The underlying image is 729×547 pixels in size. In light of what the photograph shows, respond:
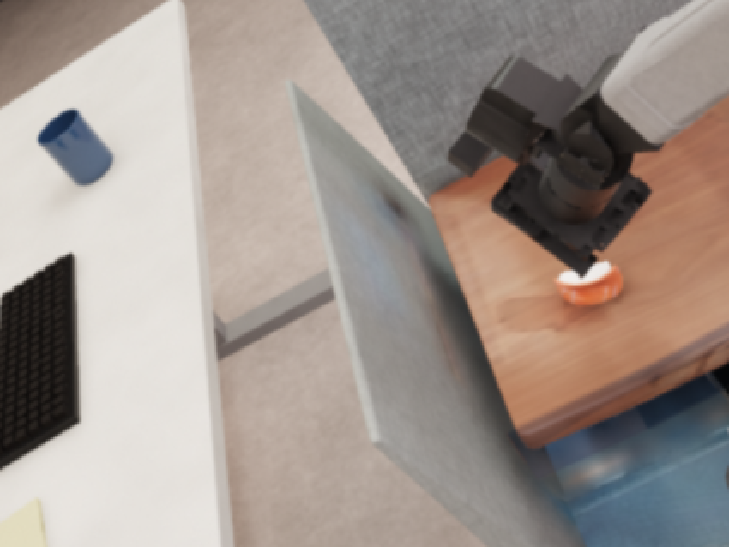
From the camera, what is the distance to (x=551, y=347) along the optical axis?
3.327 ft

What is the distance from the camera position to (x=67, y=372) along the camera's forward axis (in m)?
1.298

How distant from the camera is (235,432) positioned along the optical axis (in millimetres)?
2234

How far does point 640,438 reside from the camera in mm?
1139

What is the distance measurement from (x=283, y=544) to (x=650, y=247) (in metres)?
1.138

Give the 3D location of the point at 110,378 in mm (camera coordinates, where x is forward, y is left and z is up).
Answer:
(1267, 314, -129)

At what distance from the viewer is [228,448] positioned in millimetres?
2210

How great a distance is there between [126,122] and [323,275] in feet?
2.498

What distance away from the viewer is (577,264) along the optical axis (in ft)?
2.944

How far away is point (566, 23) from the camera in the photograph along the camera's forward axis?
3.848ft

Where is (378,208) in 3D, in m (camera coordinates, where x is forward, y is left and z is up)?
(1.268, -0.015, 0.077)

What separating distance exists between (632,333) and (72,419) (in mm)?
657

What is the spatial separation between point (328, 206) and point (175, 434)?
300 millimetres

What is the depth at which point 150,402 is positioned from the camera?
1.194 m
